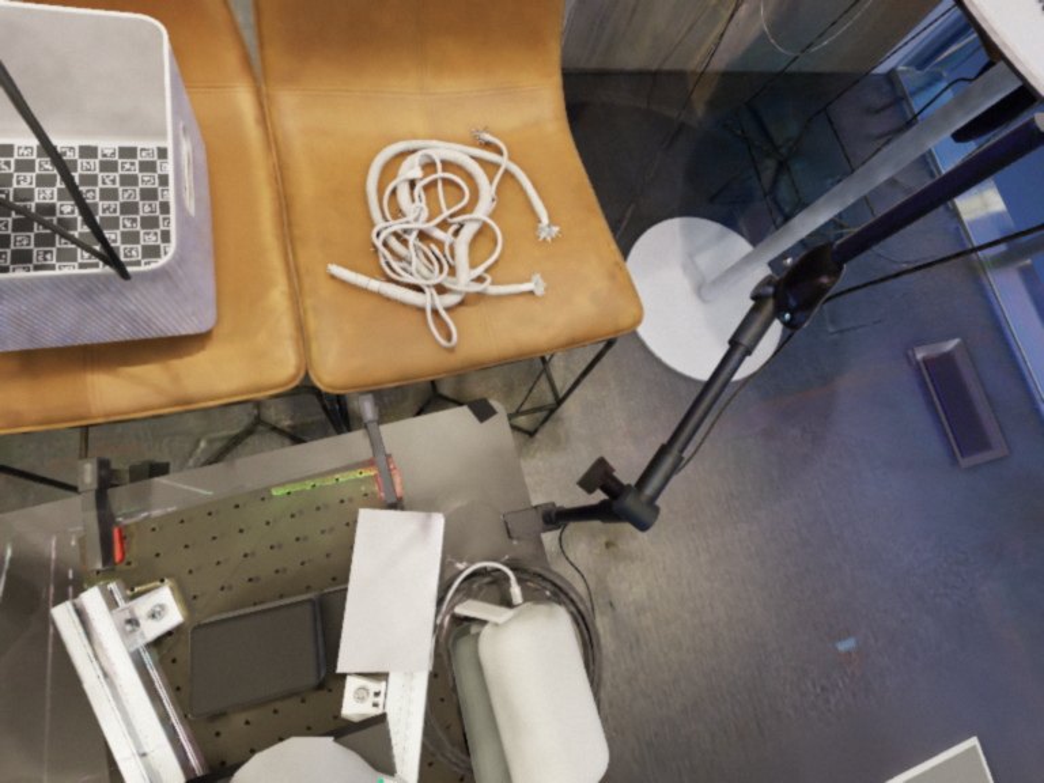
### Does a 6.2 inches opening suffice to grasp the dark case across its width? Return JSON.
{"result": true}

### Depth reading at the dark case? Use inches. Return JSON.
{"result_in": 16.8}

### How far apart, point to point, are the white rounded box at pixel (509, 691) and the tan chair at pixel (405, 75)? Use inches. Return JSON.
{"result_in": 30.5}

